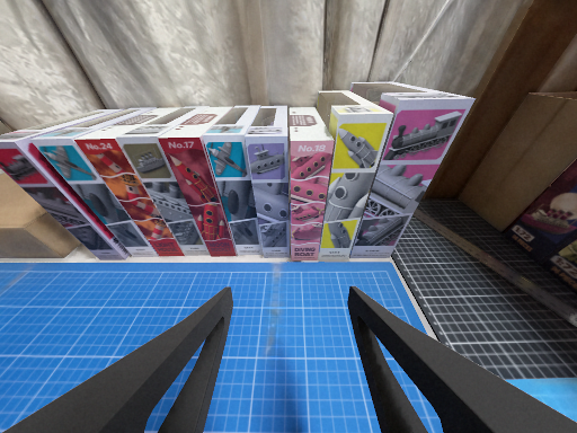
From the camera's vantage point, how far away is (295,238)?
0.250 metres

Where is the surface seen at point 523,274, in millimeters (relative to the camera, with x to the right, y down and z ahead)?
(324, 80, 255)

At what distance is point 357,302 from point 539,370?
0.810ft

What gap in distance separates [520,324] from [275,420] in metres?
0.281

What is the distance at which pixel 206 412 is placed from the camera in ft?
0.246

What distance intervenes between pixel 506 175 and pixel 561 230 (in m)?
0.106

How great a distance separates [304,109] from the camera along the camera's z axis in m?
0.271

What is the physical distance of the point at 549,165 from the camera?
25.3 centimetres

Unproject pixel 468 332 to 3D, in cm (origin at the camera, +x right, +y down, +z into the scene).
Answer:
(19.7, 12.7, 20.3)

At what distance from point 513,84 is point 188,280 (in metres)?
0.546

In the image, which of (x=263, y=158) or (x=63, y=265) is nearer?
(x=263, y=158)

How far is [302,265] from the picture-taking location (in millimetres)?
272

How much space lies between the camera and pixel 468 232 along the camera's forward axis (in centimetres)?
31.8

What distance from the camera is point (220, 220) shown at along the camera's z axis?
242mm

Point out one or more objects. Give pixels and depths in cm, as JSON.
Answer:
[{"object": "teal figure box", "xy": [233, 184], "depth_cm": 21.0}, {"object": "purple figure box", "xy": [268, 118], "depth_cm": 22.2}, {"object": "pink figure box", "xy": [307, 230], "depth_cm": 24.0}, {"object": "red figure box", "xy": [197, 178], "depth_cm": 20.2}, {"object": "upright brown cardboard box", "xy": [513, 176], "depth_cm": 29.5}, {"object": "magenta figure box", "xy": [401, 159], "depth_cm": 18.2}]

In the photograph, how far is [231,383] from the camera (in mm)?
173

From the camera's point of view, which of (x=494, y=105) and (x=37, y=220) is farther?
(x=494, y=105)
